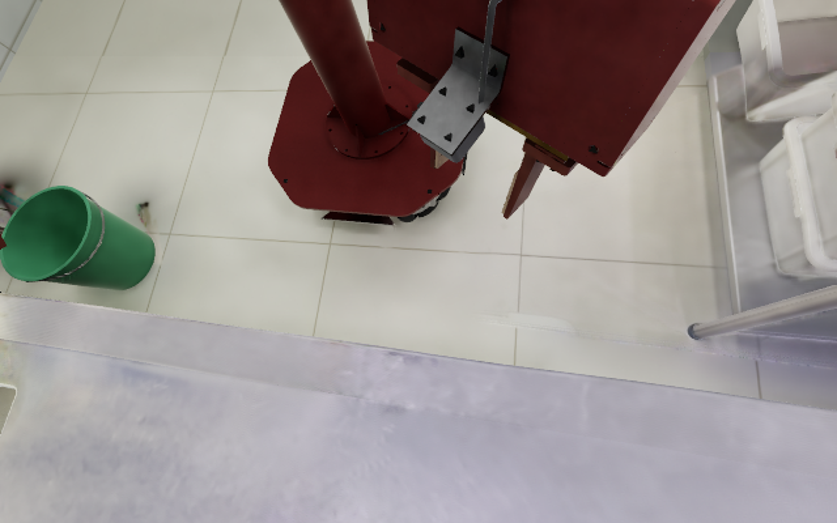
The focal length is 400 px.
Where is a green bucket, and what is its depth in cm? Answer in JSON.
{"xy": [64, 219], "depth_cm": 128.0}
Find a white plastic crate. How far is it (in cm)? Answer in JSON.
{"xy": [787, 234], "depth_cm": 86.2}
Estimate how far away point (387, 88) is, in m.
1.140
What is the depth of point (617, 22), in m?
0.126
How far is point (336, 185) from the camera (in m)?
1.085
